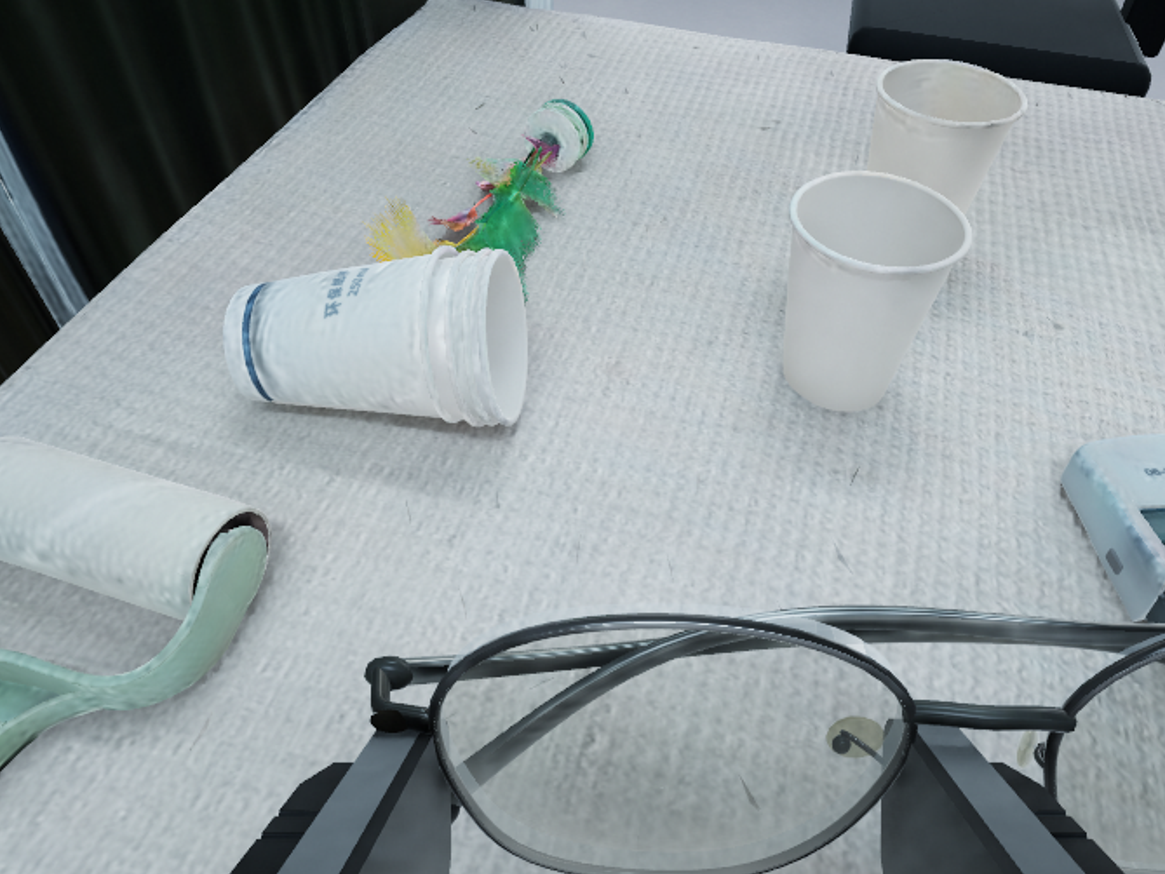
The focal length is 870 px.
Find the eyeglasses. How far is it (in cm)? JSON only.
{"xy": [791, 707], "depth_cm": 9.0}
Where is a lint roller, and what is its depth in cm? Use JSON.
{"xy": [53, 512], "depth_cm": 29.3}
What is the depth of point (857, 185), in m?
0.388
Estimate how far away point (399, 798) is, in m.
0.082
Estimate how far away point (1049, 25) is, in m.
1.338
